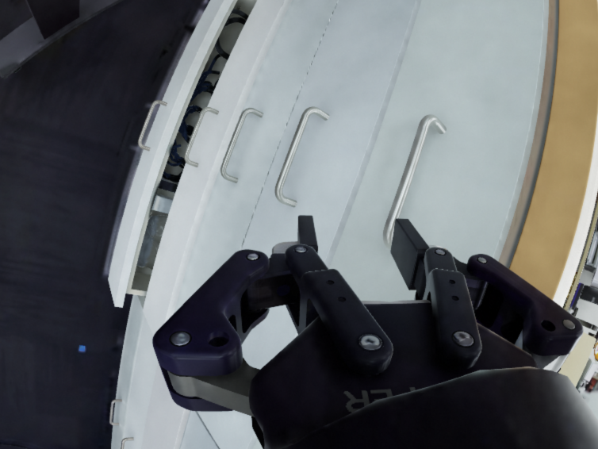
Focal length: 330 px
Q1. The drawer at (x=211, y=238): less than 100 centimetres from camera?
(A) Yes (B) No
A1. (A) Yes

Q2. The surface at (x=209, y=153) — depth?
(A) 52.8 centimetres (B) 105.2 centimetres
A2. (A) 52.8 centimetres

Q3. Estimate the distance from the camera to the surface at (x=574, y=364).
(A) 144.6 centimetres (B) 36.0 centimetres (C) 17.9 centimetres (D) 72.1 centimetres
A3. (C) 17.9 centimetres

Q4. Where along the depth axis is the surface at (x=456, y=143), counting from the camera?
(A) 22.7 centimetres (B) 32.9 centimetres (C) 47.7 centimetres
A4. (A) 22.7 centimetres

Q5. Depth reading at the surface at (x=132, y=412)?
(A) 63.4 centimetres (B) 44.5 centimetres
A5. (A) 63.4 centimetres

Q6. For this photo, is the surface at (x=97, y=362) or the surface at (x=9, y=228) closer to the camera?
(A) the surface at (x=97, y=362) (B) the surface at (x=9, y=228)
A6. (B) the surface at (x=9, y=228)

